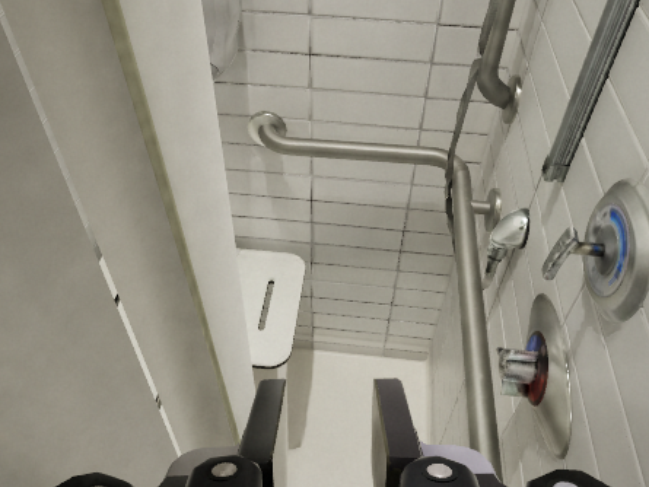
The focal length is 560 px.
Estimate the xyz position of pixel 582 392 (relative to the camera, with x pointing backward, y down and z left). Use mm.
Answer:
(-567, 154, -266)

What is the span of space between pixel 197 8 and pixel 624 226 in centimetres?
46.6

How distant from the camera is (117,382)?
0.234m

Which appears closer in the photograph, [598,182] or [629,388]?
[629,388]

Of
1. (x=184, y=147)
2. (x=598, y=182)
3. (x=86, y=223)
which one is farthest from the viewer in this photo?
(x=86, y=223)

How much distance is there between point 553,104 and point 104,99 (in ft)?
2.292

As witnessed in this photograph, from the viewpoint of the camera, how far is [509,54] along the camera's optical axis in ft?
3.360

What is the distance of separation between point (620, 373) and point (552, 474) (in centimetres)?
47.1

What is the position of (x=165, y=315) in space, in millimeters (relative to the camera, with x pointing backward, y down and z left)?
(-271, 35, 78)

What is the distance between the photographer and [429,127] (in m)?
1.154

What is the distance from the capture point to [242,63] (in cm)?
109.9

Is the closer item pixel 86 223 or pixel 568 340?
pixel 568 340

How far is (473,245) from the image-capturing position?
0.940 metres

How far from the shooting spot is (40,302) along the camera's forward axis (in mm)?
183

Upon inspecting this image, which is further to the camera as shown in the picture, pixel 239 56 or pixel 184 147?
pixel 239 56

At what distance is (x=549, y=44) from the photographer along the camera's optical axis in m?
0.799

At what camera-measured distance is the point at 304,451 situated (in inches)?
61.99

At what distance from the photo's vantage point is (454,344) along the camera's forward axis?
1.322 metres

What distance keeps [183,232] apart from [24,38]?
0.077m

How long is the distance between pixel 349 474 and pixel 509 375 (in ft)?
3.312

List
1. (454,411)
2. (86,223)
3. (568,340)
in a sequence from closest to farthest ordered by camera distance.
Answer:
(568,340) < (454,411) < (86,223)

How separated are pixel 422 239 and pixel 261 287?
41.7cm

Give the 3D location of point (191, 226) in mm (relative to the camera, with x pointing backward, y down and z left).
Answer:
(-120, -4, 29)
